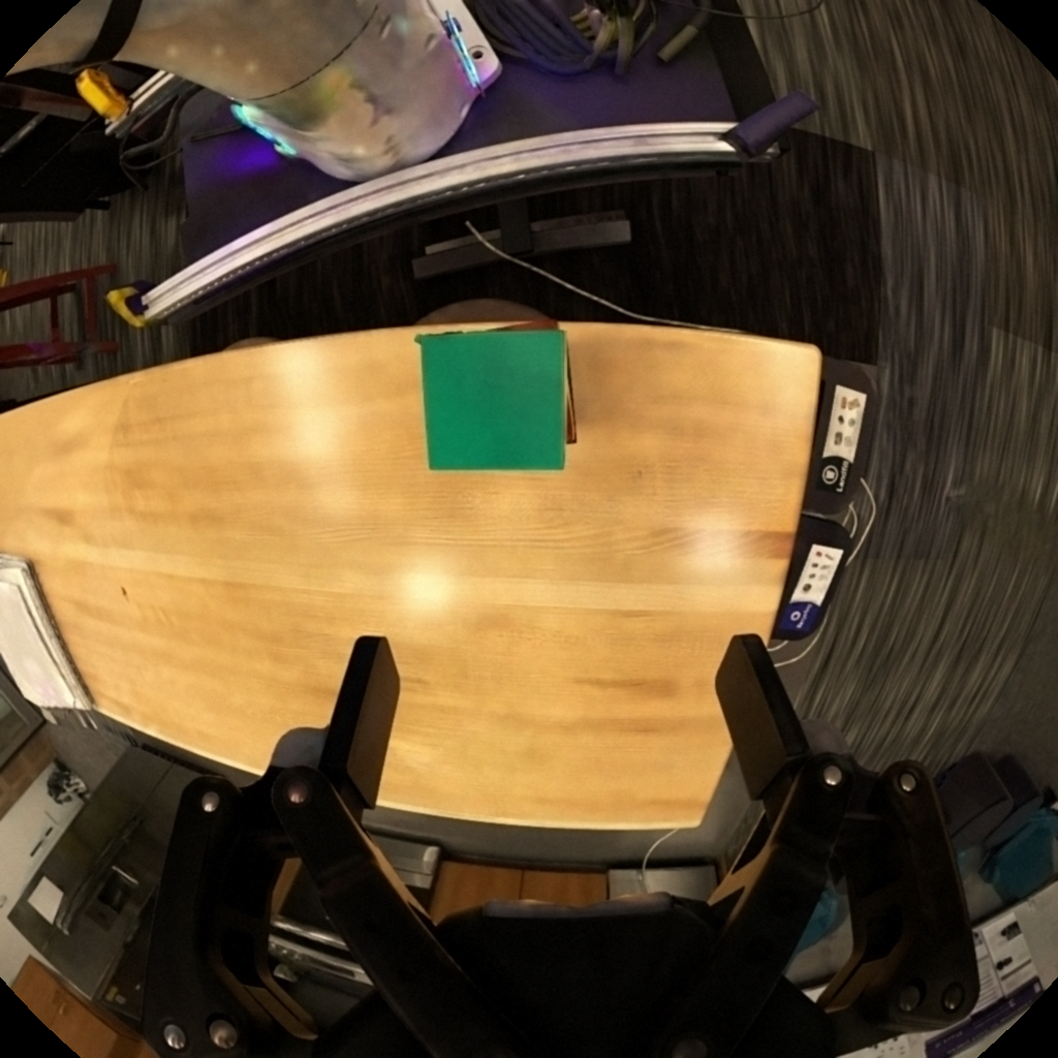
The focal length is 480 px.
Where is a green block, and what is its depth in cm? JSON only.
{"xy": [518, 393], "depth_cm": 14.1}
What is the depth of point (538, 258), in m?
1.163
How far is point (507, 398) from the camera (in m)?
0.142
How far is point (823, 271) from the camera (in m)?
1.066
